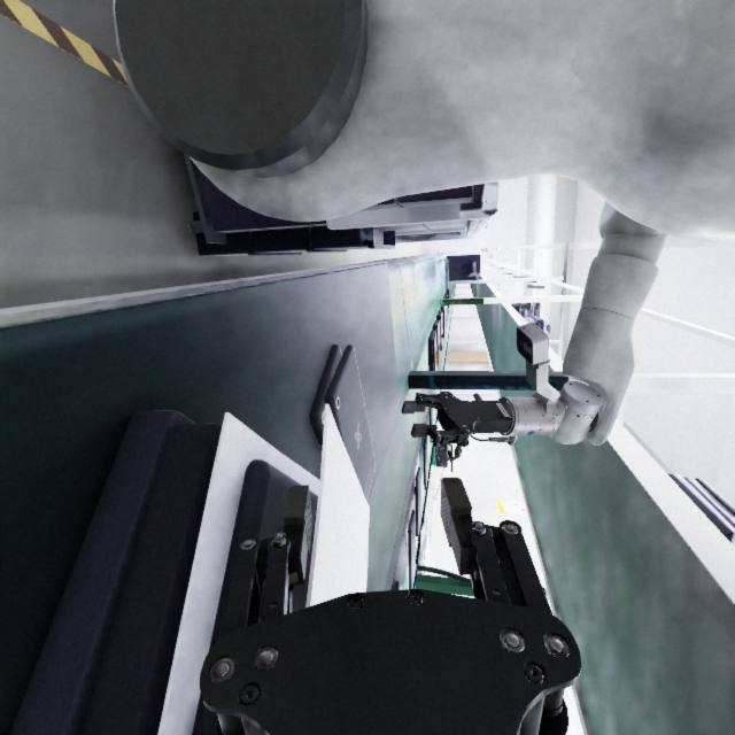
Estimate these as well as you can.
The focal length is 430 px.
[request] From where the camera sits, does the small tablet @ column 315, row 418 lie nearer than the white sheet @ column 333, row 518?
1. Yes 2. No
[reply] 2.
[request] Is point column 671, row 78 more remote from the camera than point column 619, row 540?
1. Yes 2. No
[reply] 2.
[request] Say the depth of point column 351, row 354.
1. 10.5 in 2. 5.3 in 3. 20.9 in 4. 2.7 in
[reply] 3.
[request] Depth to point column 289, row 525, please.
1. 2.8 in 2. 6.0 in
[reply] 2.
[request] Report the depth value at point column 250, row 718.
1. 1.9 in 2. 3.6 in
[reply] 2.
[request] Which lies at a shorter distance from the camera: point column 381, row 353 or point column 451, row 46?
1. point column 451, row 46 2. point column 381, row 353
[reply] 1.
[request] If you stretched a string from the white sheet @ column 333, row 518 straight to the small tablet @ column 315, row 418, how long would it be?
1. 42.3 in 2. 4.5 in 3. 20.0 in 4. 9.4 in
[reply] 4.
